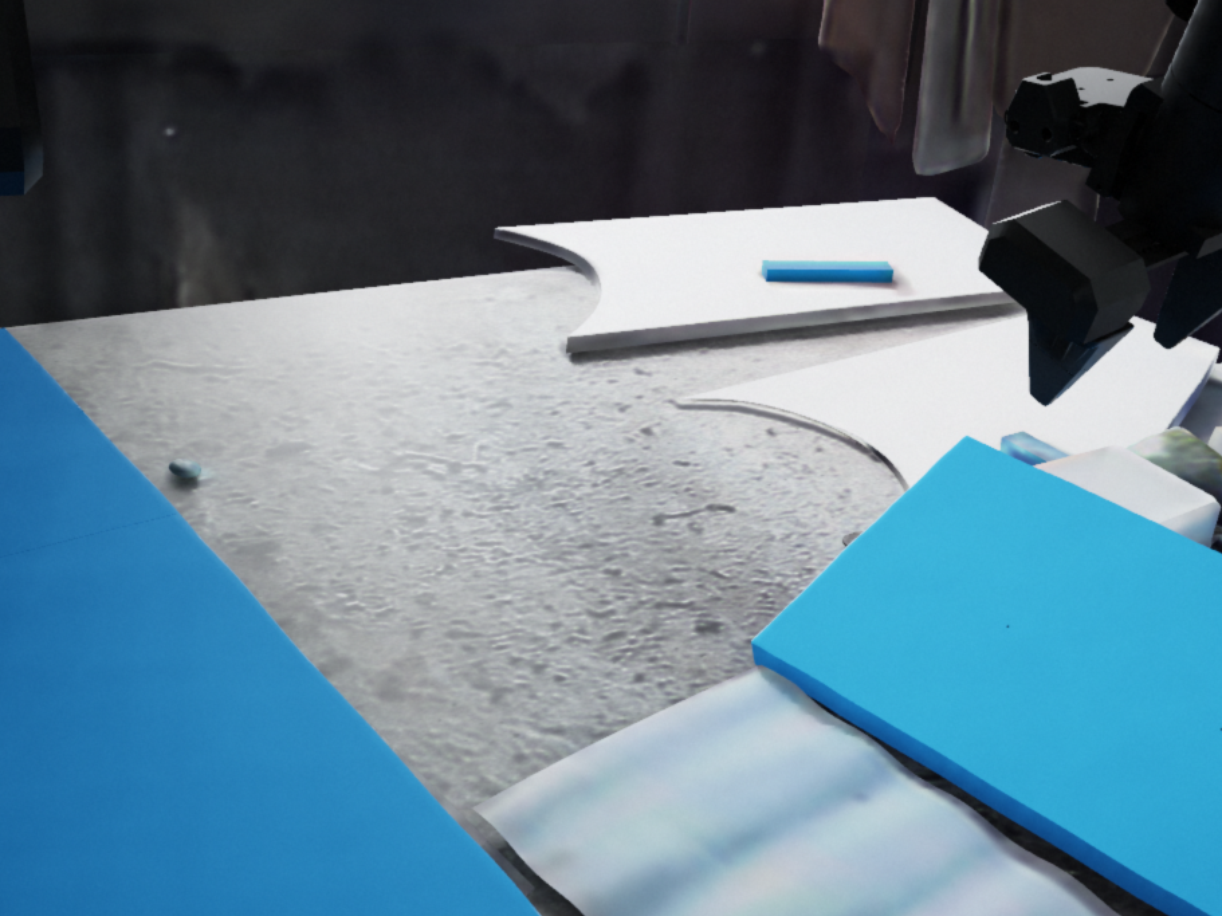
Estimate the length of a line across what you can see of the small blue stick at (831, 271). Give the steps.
Actual size ≈ 10.7 cm
Edge pixels: (762, 271), (893, 271)
Size in the image = 893 − 762 = 131 px
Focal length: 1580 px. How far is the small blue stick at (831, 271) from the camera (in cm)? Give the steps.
Depth = focal length × actual size ÷ size in the image = 1580 × 10.7 ÷ 131 = 129.1 cm
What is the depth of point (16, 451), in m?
0.89
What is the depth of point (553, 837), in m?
0.66
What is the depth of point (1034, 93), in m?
0.68
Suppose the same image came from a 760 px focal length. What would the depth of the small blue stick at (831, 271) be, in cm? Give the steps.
Depth = focal length × actual size ÷ size in the image = 760 × 10.7 ÷ 131 = 62.1 cm
